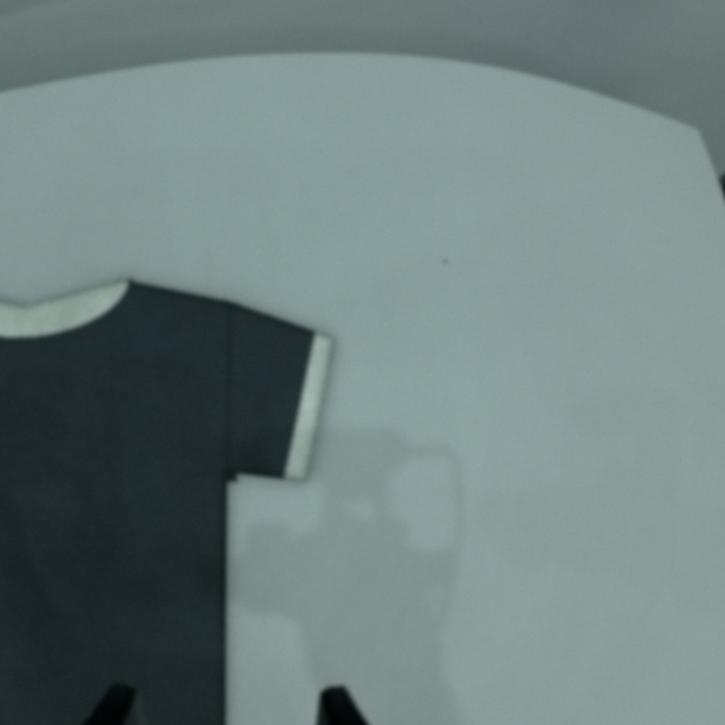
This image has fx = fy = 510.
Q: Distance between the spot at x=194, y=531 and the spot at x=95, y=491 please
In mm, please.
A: 71 mm.
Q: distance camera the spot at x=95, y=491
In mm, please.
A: 289 mm.
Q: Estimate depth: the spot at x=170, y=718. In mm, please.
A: 265 mm.
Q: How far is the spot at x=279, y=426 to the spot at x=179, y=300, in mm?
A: 109 mm.
